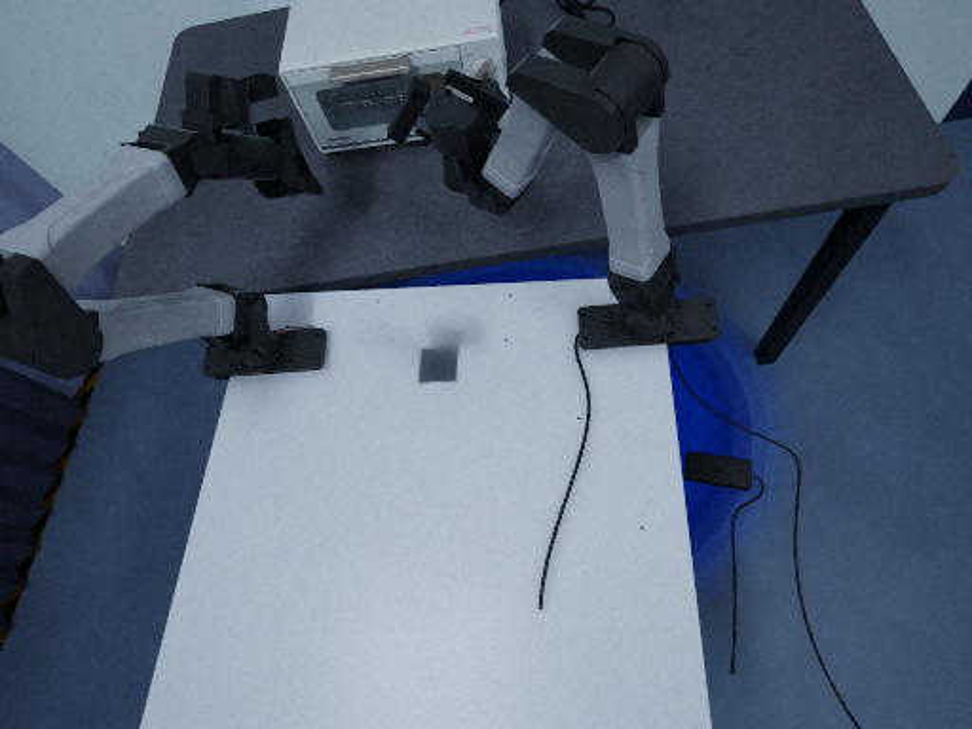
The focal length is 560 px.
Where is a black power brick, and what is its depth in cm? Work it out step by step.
Pixel: (710, 466)
Edges: (685, 465), (751, 476)
Apparent size = sqrt((751 - 685)^2 + (476 - 465)^2) = 67 px
Physical size: about 16.1 cm
Distance from the camera = focal length * physical size / apparent size = 560 * 16.1 / 67 = 134.6 cm
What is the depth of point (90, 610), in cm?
155.7
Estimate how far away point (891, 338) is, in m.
1.558
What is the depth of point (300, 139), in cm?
112.4
